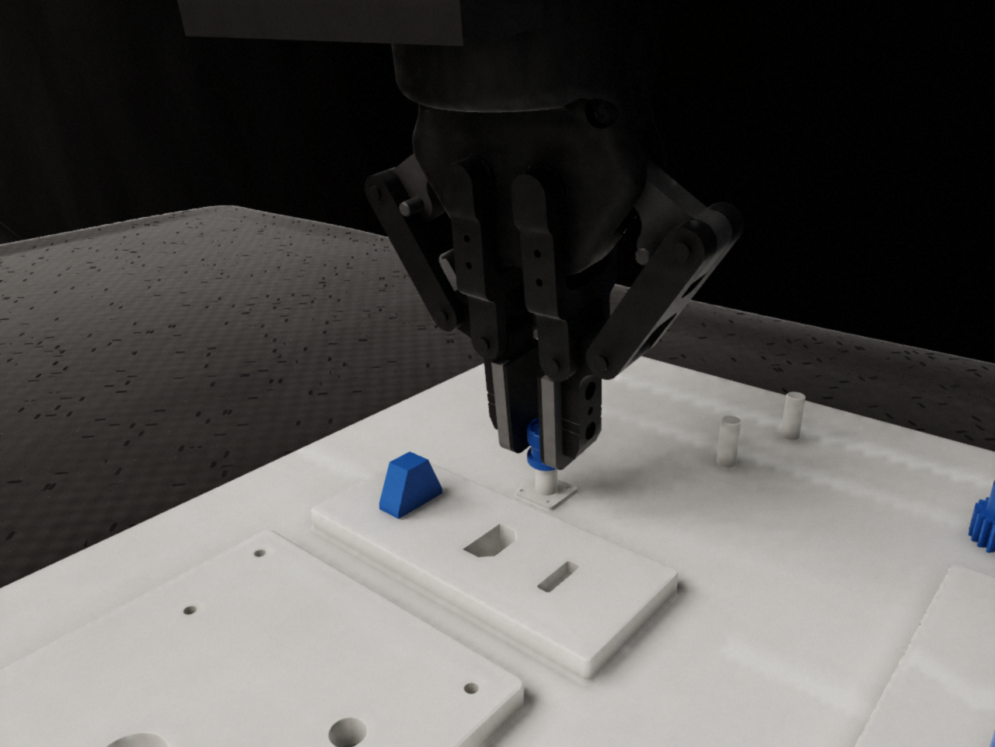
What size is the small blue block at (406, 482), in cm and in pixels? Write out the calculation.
Actual span ≈ 2.0 cm
Edges: (380, 498), (432, 468)
Apparent span = √((432 − 380)² + (498 − 468)²) = 60 px
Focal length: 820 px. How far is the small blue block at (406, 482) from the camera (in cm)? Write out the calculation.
Depth = focal length × actual span ÷ apparent span = 820 × 2.0 ÷ 60 = 27.3 cm
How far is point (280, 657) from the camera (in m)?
0.219
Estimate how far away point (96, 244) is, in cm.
68.6
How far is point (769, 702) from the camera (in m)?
0.213
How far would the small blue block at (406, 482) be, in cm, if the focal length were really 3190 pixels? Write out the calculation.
Depth = focal length × actual span ÷ apparent span = 3190 × 2.0 ÷ 60 = 106.3 cm
